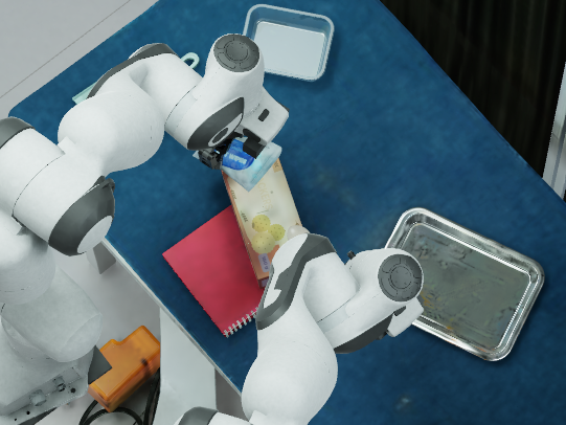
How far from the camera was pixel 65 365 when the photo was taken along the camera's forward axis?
416.9cm

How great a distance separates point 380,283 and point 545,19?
63.2cm

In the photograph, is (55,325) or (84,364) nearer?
(55,325)

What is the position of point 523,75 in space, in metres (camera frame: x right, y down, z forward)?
(0.403, -0.229, 4.483)

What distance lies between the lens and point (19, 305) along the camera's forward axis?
3.901 m

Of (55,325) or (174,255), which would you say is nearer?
(55,325)

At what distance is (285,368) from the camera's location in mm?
3539

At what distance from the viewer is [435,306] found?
428.5cm

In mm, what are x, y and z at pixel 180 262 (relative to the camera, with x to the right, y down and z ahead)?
(-164, 79, 4305)

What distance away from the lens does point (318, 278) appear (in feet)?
12.499

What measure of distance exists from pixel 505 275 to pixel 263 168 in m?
0.429

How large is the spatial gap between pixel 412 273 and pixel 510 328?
0.498 metres

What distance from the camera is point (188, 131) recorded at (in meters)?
3.946

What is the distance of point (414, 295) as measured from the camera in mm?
3814

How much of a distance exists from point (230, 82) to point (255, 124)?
0.141 metres

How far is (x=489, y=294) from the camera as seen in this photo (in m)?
4.289
